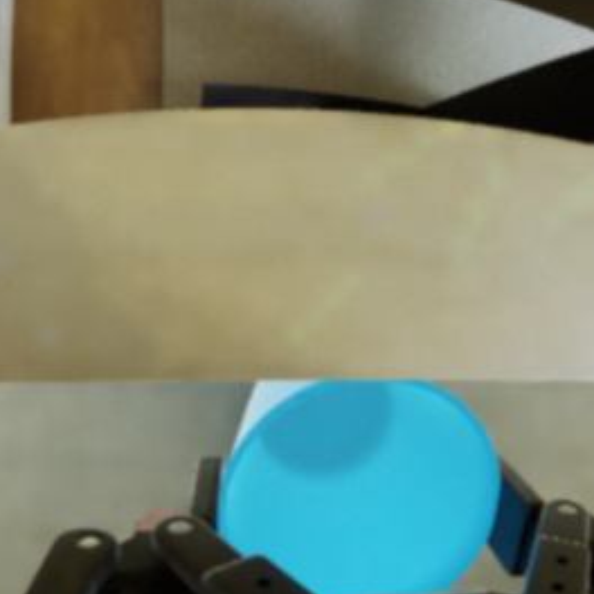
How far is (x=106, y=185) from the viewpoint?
5.3cm

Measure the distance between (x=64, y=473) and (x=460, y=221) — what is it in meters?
0.229

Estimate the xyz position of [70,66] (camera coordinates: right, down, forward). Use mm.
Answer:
(-306, -341, 704)

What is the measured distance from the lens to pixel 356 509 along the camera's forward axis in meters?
0.190

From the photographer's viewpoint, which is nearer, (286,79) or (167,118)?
(167,118)

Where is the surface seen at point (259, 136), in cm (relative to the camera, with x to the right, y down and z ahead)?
(-0.3, -1.6, 5.4)

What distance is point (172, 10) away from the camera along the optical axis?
0.704m

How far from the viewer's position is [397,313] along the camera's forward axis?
0.191 ft

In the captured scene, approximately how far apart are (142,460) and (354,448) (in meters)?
0.094

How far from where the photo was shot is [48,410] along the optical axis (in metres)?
0.224

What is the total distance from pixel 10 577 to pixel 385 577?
0.672 feet

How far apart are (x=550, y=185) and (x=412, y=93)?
77.3 cm

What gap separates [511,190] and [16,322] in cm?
5.5

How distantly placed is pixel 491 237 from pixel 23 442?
0.232 metres

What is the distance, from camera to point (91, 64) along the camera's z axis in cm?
70.7

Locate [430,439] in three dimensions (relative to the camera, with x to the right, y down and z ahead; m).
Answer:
(0.045, 0.046, 0.177)

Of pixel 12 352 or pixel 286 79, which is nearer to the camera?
pixel 12 352

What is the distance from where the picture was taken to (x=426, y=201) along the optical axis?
0.057m

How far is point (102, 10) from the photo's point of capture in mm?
697

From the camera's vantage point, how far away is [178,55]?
28.17 inches
